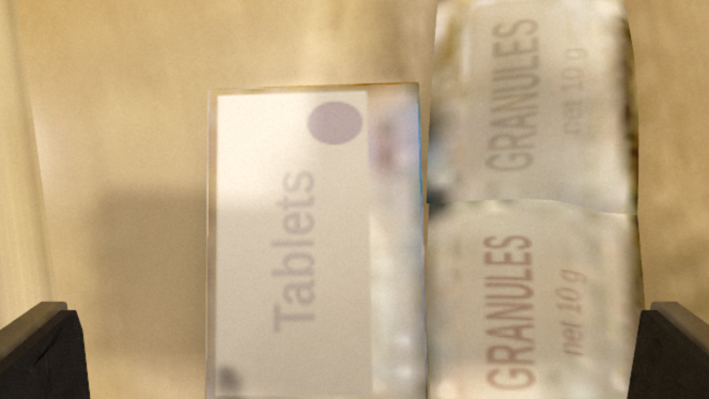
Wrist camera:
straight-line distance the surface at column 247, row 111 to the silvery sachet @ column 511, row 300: 4.1 inches
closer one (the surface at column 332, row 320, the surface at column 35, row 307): the surface at column 35, row 307
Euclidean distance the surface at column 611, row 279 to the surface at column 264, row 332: 4.5 inches
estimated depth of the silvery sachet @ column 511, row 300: 7.4 inches
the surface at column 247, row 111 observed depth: 7.0 inches
